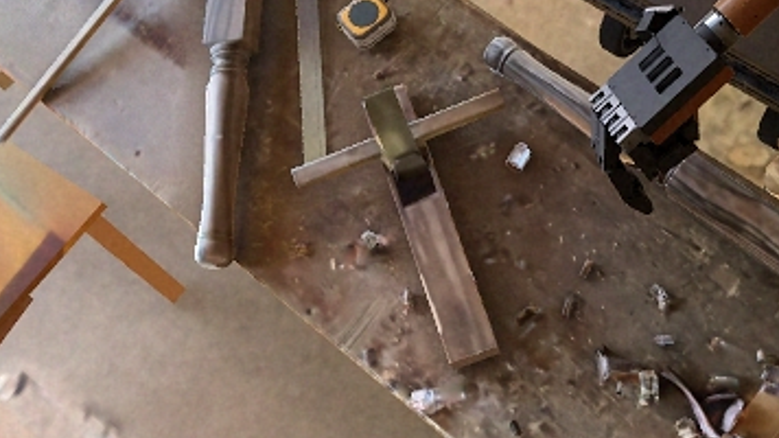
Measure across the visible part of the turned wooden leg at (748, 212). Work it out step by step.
True size ≈ 6.5 cm
Edge pixels: (729, 240), (759, 196)
Size in the image = √((759 - 729)² + (240 - 196)²) = 53 px
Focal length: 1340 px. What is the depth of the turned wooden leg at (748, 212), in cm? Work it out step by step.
Distance from the camera = focal length · true size / size in the image = 1340 · 6.5 / 53 = 164.3 cm
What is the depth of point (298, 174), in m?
1.72
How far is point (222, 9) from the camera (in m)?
1.85
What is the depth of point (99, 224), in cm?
213.3
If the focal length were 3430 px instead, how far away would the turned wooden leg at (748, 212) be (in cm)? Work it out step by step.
Distance from the camera = focal length · true size / size in the image = 3430 · 6.5 / 53 = 420.7 cm
